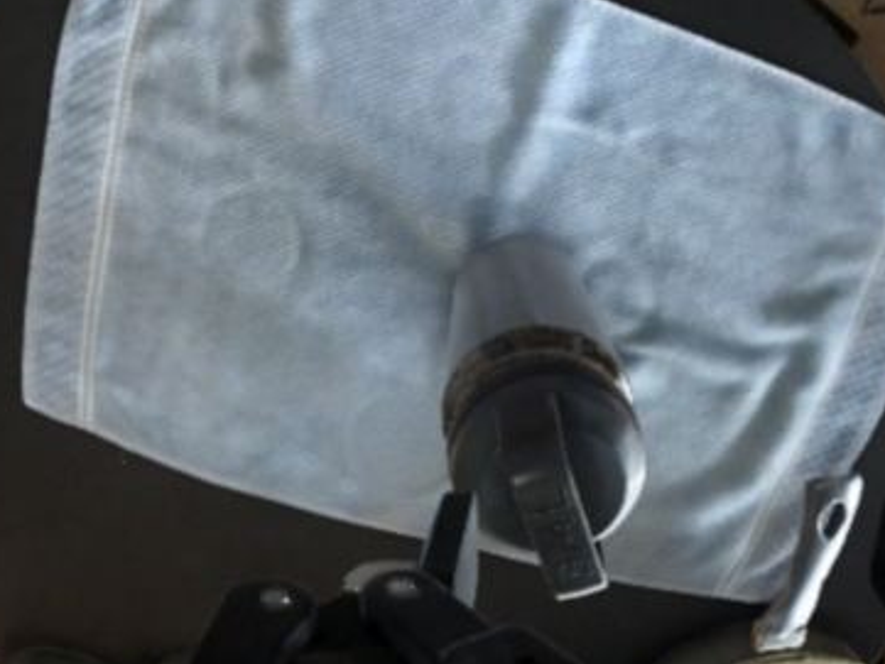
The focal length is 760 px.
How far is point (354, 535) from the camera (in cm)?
56.8
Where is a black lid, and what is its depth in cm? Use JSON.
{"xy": [569, 430], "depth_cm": 26.5}
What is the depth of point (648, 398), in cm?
54.8
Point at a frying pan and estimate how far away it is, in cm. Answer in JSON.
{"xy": [778, 621], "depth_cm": 55.4}
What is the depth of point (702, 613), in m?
0.629
